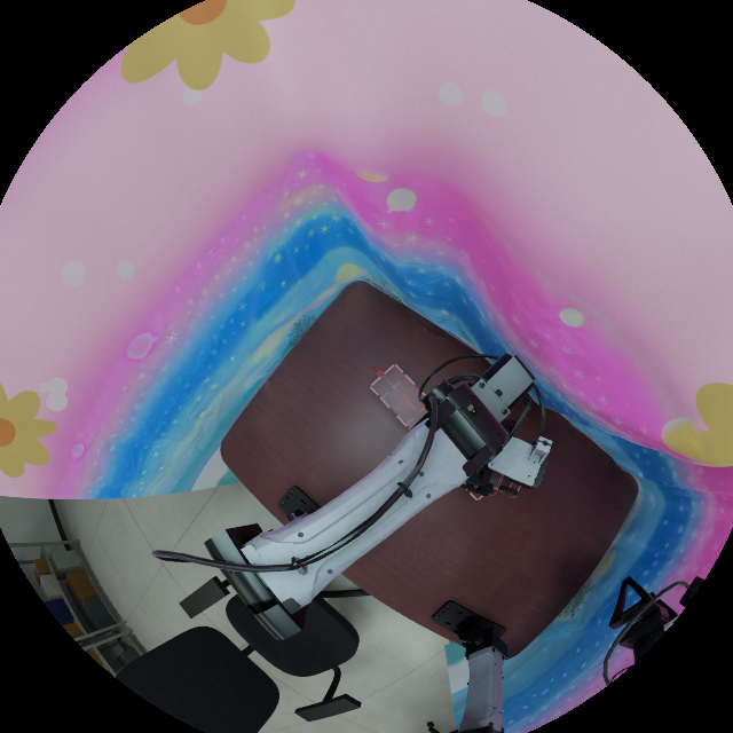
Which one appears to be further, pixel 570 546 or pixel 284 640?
pixel 284 640

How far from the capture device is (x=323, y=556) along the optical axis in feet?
0.496

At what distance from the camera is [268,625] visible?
0.397ft

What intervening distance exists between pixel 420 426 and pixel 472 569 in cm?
51.6

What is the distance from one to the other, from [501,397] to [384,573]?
49.6 centimetres

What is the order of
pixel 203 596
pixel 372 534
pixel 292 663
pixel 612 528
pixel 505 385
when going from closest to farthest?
pixel 372 534, pixel 505 385, pixel 612 528, pixel 203 596, pixel 292 663

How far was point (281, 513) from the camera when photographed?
56.8 centimetres

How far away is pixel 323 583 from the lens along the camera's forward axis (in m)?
0.149

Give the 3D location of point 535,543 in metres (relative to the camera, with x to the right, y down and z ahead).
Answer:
(0.389, 0.408, 0.460)

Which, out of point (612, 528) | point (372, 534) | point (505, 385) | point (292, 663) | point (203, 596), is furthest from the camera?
point (292, 663)

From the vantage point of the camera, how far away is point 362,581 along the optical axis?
1.627 ft

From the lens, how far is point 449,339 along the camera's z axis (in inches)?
24.83

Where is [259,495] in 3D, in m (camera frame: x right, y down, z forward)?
(-0.261, 0.314, 0.587)

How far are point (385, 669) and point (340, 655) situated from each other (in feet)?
2.466

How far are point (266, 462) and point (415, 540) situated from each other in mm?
390

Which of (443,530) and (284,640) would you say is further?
(284,640)

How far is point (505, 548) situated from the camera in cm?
47.1

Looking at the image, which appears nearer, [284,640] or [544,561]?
[544,561]

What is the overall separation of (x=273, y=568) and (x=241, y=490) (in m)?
1.453

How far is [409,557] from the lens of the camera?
0.501 meters

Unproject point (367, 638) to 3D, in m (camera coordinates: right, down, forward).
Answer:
(0.003, 1.477, 0.978)

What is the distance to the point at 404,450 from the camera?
20.5 centimetres

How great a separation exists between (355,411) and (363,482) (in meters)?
0.425
